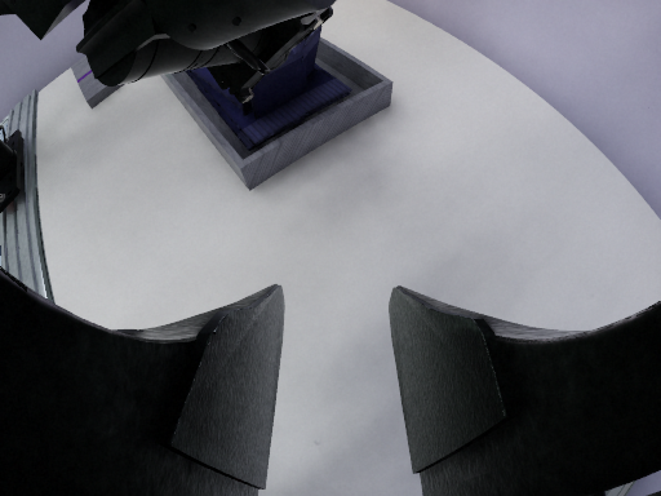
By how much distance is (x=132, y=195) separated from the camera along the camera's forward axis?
352 mm

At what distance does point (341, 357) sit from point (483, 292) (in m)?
0.144

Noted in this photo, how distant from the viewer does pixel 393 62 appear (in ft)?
1.408

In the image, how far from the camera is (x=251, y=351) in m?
0.072

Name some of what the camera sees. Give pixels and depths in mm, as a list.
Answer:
- box [356,109]: 353 mm

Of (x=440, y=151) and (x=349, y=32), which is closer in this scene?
(x=440, y=151)

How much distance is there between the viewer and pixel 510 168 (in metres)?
0.346

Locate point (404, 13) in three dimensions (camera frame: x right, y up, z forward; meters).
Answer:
(0.136, 0.428, 0.498)

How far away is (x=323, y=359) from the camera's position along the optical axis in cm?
27.2

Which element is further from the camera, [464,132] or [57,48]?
[57,48]

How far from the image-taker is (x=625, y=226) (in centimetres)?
30.9

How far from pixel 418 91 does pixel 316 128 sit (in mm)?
169

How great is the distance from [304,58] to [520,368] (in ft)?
1.216

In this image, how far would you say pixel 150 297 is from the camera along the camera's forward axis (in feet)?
0.983

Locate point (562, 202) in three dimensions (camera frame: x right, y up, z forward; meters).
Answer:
(0.272, 0.054, 0.326)

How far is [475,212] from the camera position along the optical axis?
1.062 ft

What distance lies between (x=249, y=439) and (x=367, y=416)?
21.4 cm

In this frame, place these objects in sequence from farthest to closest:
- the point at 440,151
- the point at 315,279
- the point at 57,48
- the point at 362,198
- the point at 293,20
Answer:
the point at 57,48 → the point at 440,151 → the point at 362,198 → the point at 315,279 → the point at 293,20
